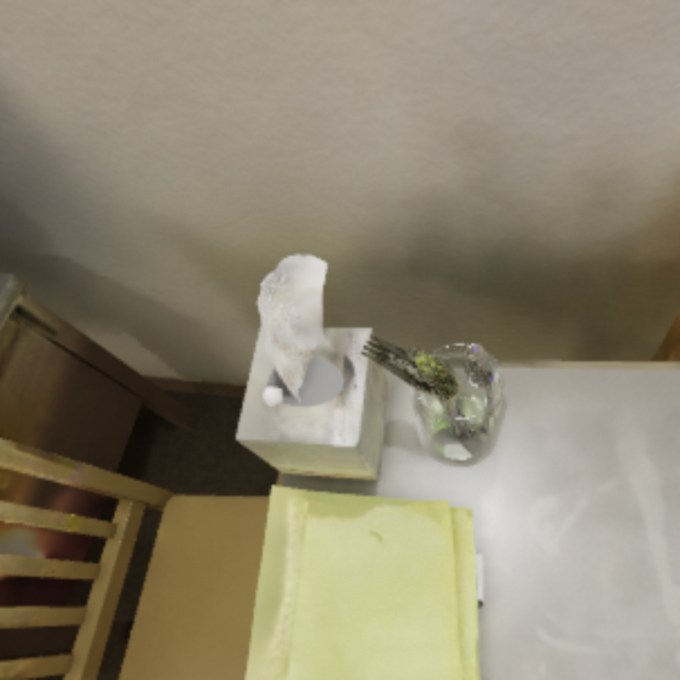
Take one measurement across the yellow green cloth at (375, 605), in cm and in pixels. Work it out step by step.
True size ≈ 20.2 cm
Endpoints: (256, 595), (477, 615)
Size in pixels = √((477 − 256)² + (615 − 595)²) = 222 px
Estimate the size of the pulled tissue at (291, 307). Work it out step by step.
True size ≈ 11.4 cm
Endpoints: (289, 390), (293, 256)
Size in pixels = √((293 − 289)² + (390 − 256)²) = 134 px
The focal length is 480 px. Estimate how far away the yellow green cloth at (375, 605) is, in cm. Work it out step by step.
Depth = focal length × true size / size in pixels = 480 × 20.2 / 222 = 43.7 cm
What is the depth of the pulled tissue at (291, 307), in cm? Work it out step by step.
Depth = focal length × true size / size in pixels = 480 × 11.4 / 134 = 40.8 cm
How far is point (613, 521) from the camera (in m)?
0.445
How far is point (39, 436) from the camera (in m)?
0.921
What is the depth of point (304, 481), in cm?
51.7
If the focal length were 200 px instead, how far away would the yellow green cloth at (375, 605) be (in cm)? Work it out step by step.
Depth = focal length × true size / size in pixels = 200 × 20.2 / 222 = 18.2 cm
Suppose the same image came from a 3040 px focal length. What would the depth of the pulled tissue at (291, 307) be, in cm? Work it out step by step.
Depth = focal length × true size / size in pixels = 3040 × 11.4 / 134 = 258.6 cm
